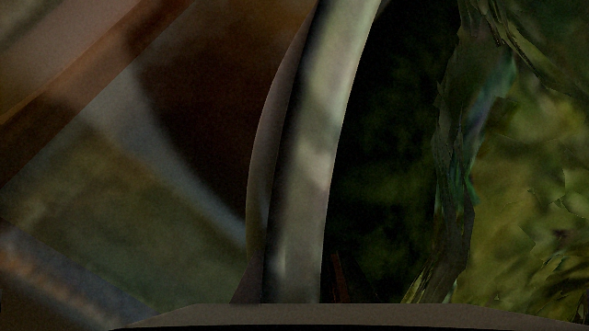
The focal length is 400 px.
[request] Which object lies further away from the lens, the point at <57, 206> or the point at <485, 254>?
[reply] Probably the point at <57, 206>.
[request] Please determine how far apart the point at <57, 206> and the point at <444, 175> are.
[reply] 233mm or so.
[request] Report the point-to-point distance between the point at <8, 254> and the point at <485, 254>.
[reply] Approximately 258mm.
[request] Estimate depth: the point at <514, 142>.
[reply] That's 162mm.
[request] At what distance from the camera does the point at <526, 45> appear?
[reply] That's 172mm.
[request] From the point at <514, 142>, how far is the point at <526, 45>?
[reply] I get 44mm.
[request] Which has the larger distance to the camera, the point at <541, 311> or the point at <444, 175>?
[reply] The point at <541, 311>, by depth.
